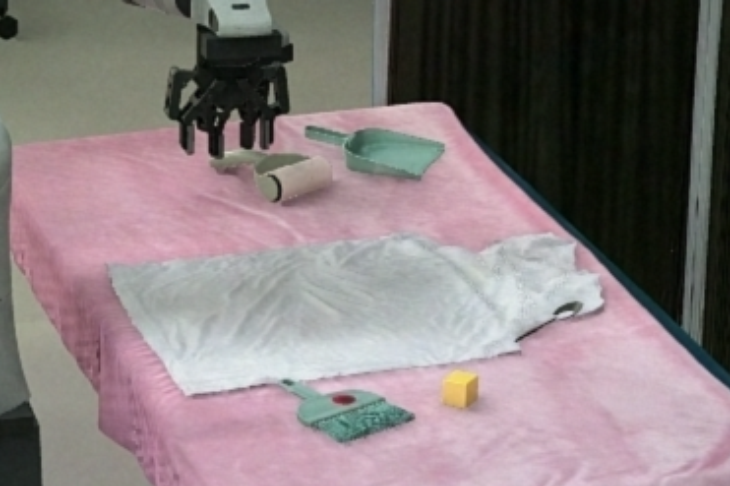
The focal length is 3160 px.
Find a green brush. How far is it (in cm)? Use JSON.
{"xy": [347, 406], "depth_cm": 378.7}
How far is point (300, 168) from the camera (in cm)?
448.6
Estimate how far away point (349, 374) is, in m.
3.898
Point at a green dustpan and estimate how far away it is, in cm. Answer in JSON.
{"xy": [359, 152], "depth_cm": 466.6}
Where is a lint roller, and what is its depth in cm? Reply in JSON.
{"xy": [286, 185], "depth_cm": 445.7}
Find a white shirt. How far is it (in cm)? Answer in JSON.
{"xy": [309, 305], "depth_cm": 411.1}
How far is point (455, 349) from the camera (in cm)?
396.5
